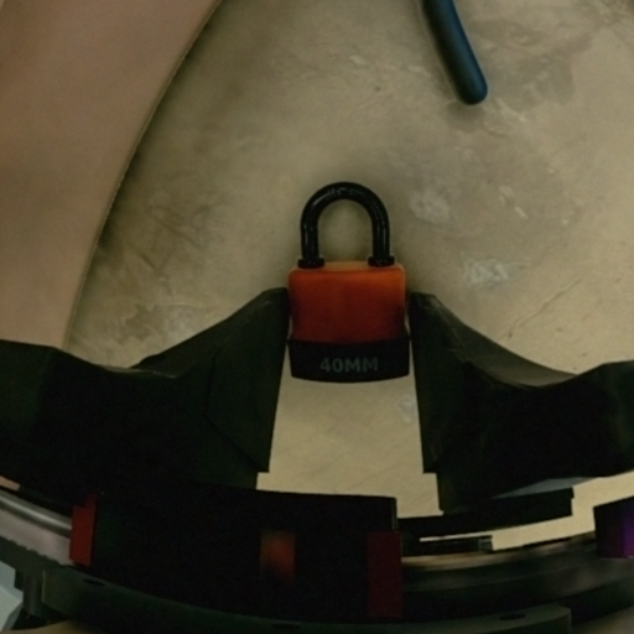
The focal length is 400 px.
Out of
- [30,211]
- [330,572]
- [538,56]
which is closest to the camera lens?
[330,572]

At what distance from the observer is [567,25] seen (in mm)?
106

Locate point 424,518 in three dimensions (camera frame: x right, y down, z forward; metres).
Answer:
(0.020, 0.041, 0.073)

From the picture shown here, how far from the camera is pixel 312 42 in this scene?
124mm

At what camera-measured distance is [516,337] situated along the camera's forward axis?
161 mm

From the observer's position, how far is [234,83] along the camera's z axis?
13.4 centimetres

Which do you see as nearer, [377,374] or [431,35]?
[431,35]

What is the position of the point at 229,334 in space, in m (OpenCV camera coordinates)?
(-0.023, 0.005, 0.103)

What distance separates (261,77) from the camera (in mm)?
132

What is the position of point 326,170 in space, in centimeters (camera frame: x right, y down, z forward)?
(0.3, -5.4, 14.3)

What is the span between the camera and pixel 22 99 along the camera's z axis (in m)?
0.062

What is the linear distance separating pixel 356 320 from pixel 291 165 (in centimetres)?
6.2

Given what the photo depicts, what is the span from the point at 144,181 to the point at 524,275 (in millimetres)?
163

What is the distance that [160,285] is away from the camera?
0.171 metres

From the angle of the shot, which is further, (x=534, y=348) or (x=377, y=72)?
(x=534, y=348)

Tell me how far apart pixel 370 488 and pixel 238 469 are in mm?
120

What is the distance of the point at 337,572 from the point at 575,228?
16.2 centimetres

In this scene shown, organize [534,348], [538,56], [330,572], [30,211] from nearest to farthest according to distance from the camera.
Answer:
[330,572] < [30,211] < [538,56] < [534,348]

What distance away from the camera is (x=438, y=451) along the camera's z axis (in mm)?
102

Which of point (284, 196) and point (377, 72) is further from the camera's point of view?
point (284, 196)

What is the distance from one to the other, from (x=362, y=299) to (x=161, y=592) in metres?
0.116

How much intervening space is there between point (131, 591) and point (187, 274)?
0.481ft

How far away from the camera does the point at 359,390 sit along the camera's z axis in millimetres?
180
